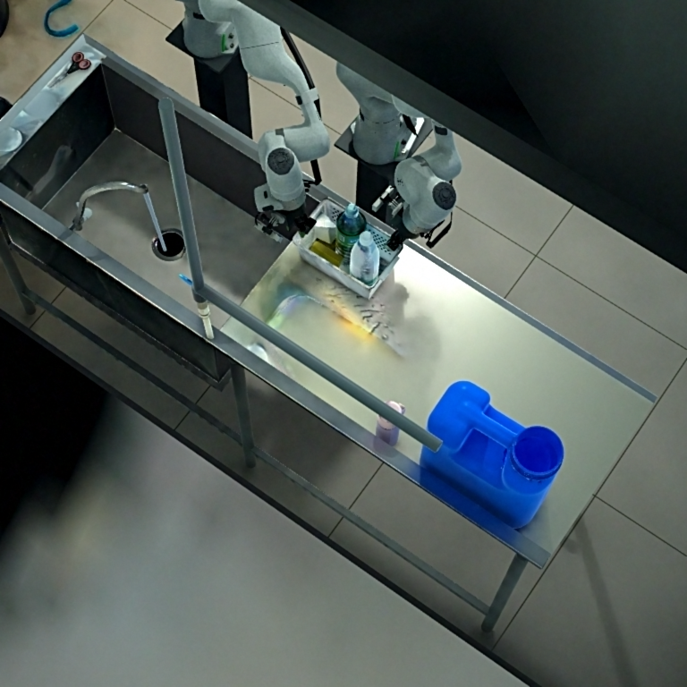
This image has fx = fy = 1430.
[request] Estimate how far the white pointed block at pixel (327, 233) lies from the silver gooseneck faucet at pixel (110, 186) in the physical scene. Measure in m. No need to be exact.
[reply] I get 0.6 metres.
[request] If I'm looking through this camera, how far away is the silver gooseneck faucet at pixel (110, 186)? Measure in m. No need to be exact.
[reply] About 3.7 metres.
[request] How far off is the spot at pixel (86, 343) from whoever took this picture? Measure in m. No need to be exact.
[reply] The depth is 4.8 metres.
